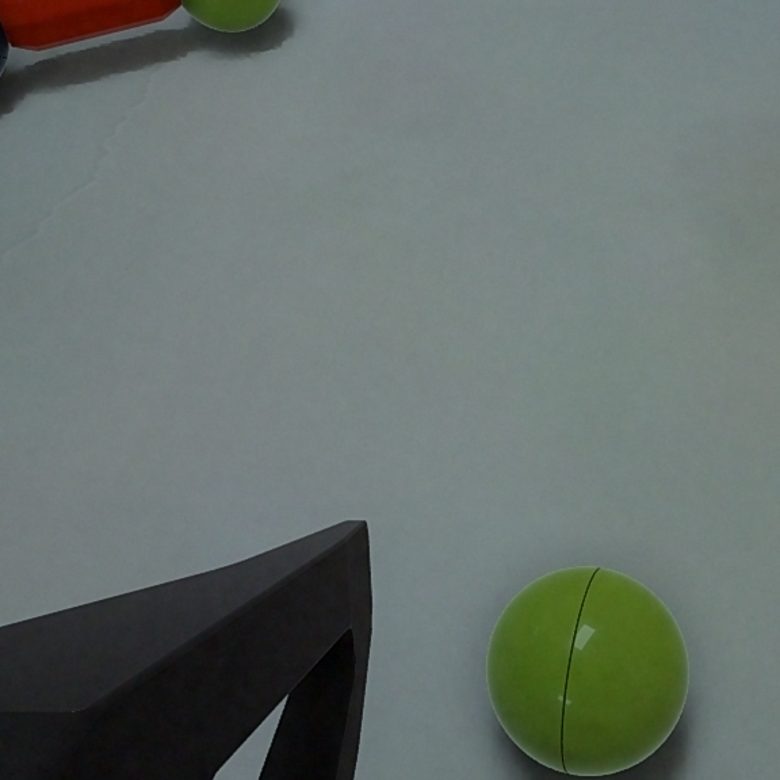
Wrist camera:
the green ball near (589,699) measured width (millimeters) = 33
